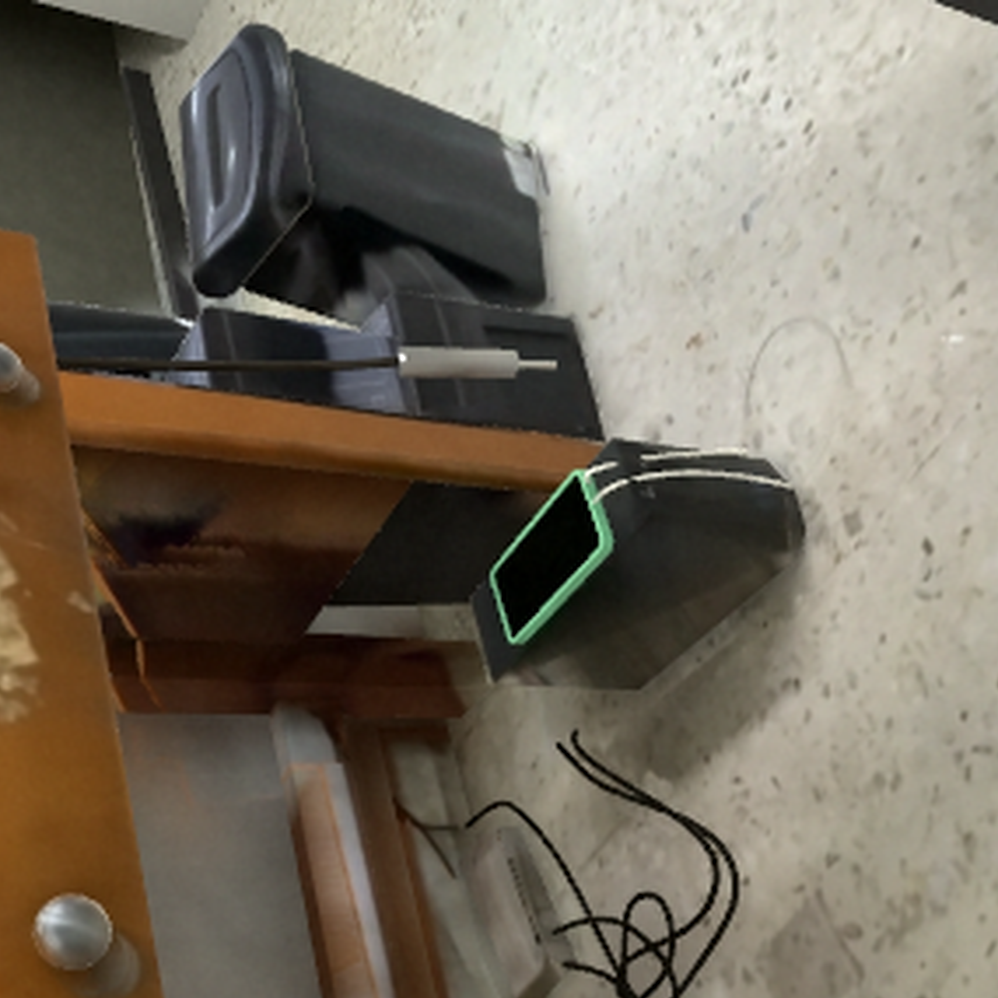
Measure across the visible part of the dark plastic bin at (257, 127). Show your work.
Real span ≈ 23.2 cm
Edges: (352, 70), (370, 318)
Span in pixels = √((370 - 352)² + (318 - 70)²) = 249 px
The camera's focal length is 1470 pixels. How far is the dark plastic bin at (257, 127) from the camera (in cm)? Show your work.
Depth = focal length × real span / span in pixels = 1470 × 23.2 / 249 = 137.0 cm
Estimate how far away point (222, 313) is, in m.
1.31
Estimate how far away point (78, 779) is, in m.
0.62
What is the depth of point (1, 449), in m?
0.70
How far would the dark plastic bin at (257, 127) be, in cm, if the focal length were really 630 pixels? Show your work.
Depth = focal length × real span / span in pixels = 630 × 23.2 / 249 = 58.7 cm
